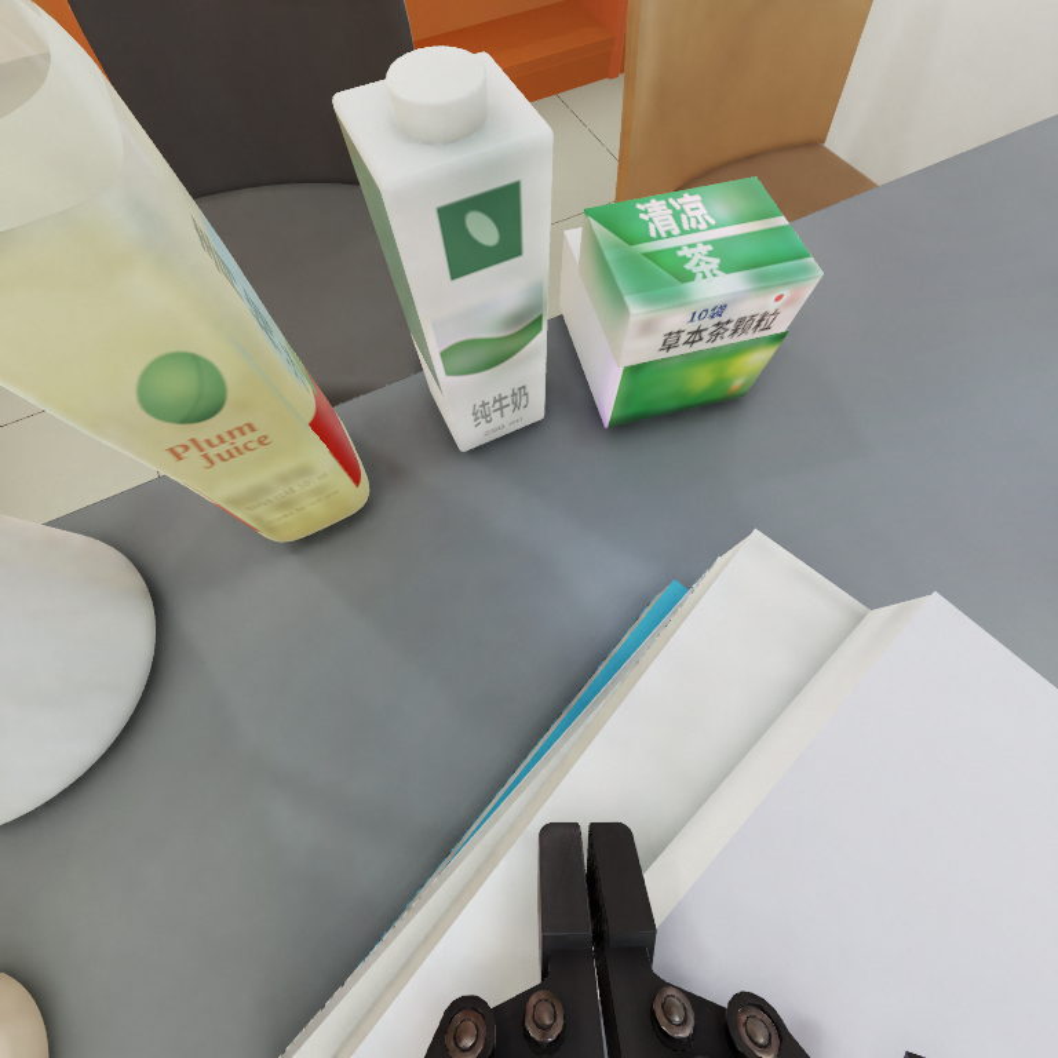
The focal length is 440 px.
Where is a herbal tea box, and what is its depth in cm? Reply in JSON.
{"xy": [728, 267], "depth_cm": 17.6}
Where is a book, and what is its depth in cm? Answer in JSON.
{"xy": [325, 1027], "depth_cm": 11.2}
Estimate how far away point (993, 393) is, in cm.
24.5
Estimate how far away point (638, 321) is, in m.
0.173
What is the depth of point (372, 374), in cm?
58.0
